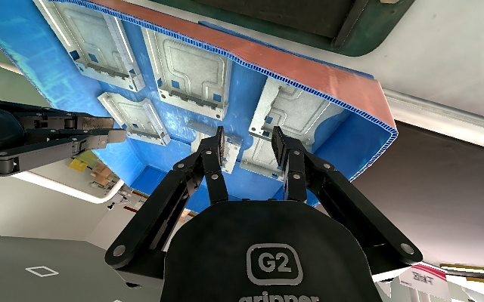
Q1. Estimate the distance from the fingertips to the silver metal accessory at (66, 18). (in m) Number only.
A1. 0.329

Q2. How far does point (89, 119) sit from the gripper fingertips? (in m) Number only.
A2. 0.232

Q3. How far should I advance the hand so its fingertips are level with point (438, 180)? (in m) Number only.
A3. 0.056

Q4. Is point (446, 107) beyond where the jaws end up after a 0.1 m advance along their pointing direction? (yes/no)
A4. No

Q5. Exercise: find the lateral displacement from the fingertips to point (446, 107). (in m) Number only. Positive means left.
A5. -0.264

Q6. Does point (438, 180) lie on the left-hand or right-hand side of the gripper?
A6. right

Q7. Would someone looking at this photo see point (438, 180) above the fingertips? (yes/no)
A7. No

